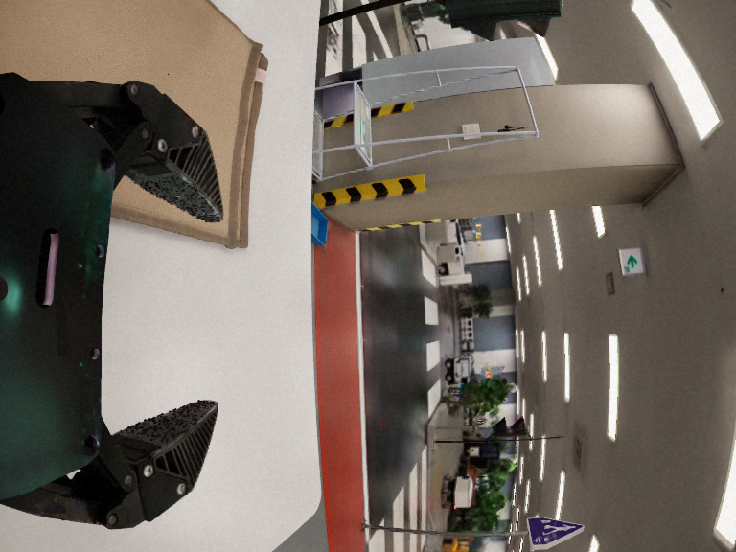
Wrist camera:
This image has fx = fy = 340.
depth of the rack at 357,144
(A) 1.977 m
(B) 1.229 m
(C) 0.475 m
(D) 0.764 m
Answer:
(A)
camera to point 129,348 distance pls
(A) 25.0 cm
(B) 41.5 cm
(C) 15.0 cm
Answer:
(A)
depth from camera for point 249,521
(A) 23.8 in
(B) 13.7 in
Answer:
(B)
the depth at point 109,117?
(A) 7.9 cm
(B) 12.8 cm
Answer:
(A)
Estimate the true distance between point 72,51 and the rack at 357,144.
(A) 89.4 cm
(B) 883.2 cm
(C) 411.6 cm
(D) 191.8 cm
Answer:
(D)
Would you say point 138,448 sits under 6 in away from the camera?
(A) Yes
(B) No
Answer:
(A)
